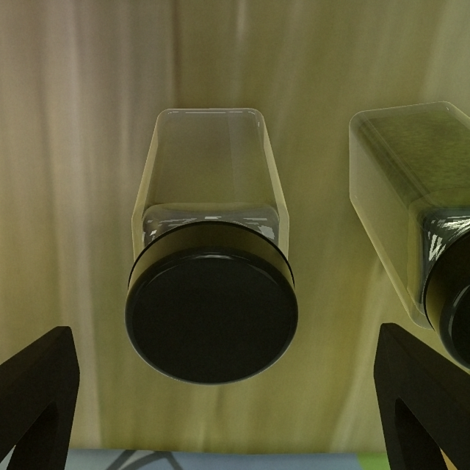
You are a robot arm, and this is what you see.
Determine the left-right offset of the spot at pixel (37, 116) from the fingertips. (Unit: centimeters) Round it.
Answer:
left: 7cm
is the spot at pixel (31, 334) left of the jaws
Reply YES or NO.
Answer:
YES
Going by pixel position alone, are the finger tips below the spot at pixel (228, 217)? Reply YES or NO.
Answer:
YES
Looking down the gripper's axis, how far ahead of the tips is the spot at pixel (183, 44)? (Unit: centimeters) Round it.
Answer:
12cm
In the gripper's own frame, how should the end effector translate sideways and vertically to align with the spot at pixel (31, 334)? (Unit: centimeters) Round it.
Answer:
left: 10cm, down: 10cm
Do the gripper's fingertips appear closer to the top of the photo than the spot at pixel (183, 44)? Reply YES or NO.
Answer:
NO
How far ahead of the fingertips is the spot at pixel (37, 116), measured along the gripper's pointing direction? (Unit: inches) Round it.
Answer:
5in
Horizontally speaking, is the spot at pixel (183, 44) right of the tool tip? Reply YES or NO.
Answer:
NO
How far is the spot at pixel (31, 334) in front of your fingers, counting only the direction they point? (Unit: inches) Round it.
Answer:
5in
